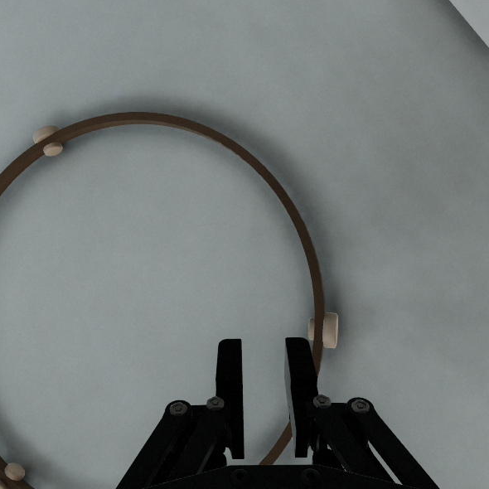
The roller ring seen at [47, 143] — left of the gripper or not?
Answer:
Yep.
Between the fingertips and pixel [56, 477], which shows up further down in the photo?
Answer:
Pixel [56, 477].
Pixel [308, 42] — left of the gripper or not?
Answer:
Nope.
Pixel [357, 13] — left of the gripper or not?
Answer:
Nope.
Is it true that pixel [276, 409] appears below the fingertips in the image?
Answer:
Yep.
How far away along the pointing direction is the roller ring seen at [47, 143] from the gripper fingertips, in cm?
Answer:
Around 10.3 cm.
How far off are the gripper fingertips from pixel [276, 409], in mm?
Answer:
Around 52 mm.
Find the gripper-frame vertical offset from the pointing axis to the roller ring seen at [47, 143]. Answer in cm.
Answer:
Up by 3.9 cm.
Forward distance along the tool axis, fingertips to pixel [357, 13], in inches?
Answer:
Around 4.4 in.
